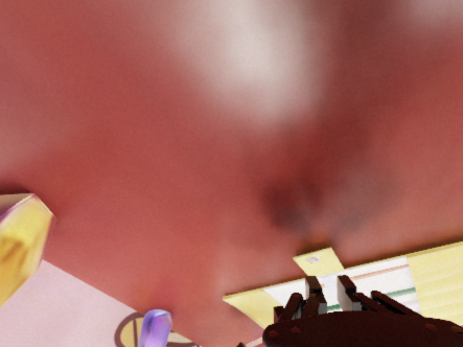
Query: Tell me how the hand must move, in its own frame, to be at the purple nail polish bottle at x=155, y=345.
Result: 152 millimetres to the left, 97 millimetres down, 74 millimetres forward
Query: Next target pixel x=455, y=294: what gripper-frame move gets the fingertips there?
Result: 141 millimetres to the right, 39 millimetres down, 67 millimetres forward
Query: Tell me which way, left or right, the TCP should go for pixel x=436, y=256.
Result: Right
Query: Which way is pixel x=353, y=278 from the fingertips, left or right, and how far?
Result: 37 millimetres to the right
Query: Point the gripper at pixel x=436, y=256: going by the camera picture, up or down?
Result: Up
Query: From where this photo was taken, how far away is pixel x=436, y=256?
Result: 208 millimetres
Query: How far forward is pixel x=353, y=278, measured from the fingertips along where the gripper points?
Result: 48 millimetres
